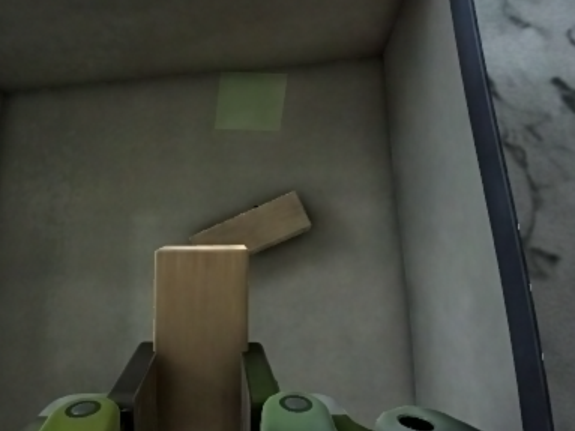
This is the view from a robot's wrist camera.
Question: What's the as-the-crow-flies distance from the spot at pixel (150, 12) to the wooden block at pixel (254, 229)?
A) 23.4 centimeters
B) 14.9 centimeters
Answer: B

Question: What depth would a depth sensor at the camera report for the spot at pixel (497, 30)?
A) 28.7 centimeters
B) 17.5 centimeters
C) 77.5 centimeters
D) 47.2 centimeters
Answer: A

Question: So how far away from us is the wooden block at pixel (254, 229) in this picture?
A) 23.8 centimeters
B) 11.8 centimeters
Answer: A

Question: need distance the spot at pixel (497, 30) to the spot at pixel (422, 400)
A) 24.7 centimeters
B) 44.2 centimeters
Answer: A

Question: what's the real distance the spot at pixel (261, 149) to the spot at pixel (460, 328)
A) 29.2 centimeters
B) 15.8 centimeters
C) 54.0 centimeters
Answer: B

